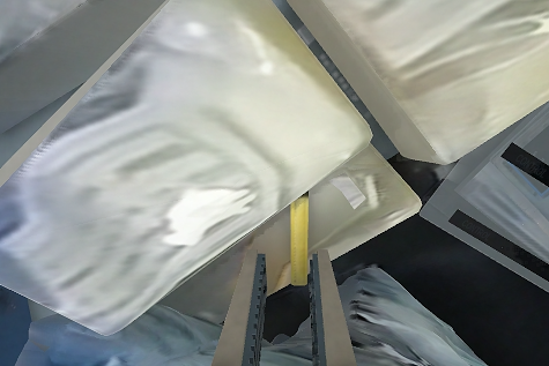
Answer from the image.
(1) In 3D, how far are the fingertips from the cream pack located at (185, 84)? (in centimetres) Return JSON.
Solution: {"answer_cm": 8.2}
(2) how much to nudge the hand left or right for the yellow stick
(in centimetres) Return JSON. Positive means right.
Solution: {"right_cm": 0.6}
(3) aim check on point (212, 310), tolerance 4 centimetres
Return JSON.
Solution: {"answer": false}
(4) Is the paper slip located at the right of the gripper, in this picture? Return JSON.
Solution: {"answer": true}
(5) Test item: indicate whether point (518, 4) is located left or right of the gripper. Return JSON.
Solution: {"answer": "right"}
